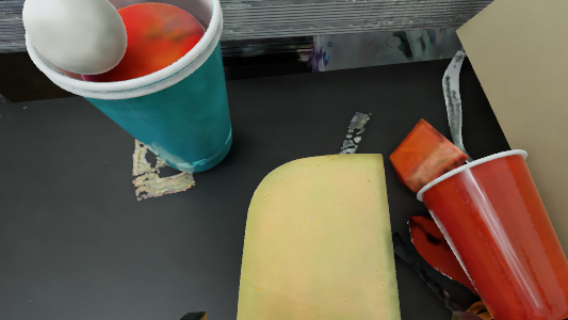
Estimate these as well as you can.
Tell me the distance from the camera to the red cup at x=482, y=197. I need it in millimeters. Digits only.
173
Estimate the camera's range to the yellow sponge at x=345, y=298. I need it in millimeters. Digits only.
137
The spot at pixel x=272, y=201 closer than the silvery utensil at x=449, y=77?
Yes
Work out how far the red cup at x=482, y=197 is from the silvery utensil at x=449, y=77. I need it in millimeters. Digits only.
162
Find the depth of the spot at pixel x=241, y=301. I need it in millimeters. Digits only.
146
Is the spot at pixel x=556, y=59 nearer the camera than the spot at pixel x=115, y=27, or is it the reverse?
spot at pixel x=115, y=27
